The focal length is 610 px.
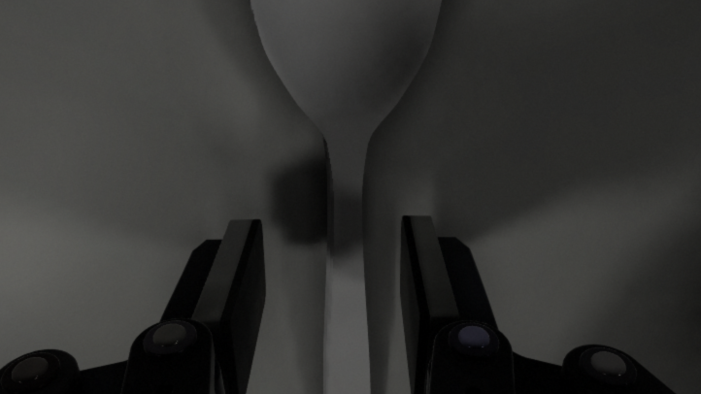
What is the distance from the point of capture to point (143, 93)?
0.130 m

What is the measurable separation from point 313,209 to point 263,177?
0.55 inches

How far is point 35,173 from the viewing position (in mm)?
139

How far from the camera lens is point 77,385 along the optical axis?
87mm

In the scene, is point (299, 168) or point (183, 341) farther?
point (299, 168)

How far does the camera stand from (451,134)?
0.443ft

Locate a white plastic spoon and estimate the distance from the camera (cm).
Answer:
[342, 93], 12.1 cm

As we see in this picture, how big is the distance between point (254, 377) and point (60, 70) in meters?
0.093

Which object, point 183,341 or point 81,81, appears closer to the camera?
point 183,341

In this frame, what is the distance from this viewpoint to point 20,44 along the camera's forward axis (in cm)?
12.5

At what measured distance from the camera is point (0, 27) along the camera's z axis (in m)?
0.124

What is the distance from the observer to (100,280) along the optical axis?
15.3cm

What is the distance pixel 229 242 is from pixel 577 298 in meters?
0.092

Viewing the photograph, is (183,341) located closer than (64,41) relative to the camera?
Yes

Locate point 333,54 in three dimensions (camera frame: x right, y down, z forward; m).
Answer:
(-0.003, -0.028, 0.121)

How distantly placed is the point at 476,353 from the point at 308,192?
65mm

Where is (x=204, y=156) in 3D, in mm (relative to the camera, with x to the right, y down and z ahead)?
(-33, -9, 137)

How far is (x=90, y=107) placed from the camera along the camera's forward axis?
5.19 inches
